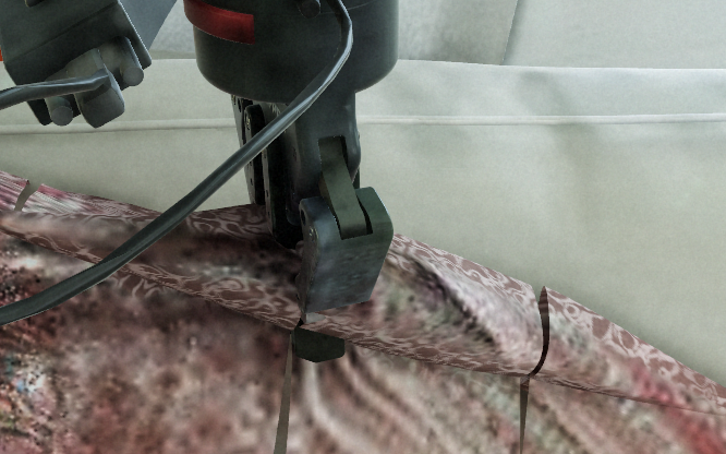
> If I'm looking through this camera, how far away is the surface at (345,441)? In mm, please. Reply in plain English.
That's 460 millimetres.
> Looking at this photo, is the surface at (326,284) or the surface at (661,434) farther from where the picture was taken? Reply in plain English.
The more distant is the surface at (661,434).
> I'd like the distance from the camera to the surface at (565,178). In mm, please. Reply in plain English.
Around 544 millimetres.
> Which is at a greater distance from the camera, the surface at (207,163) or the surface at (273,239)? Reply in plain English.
the surface at (207,163)
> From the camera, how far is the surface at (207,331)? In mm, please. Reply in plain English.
Its depth is about 432 millimetres.
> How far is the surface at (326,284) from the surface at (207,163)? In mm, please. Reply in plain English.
Approximately 168 millimetres.
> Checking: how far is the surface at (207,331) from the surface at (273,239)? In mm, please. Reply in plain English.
Roughly 49 millimetres in a straight line.
